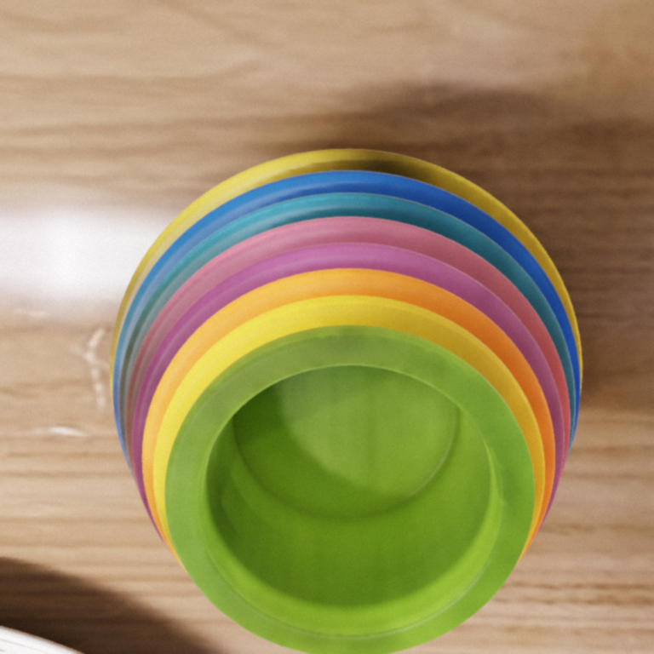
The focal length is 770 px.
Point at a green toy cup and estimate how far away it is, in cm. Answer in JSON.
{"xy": [312, 506], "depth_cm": 13.5}
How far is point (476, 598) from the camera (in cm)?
10.8
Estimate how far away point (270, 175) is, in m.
0.13
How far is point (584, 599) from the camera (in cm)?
20.6
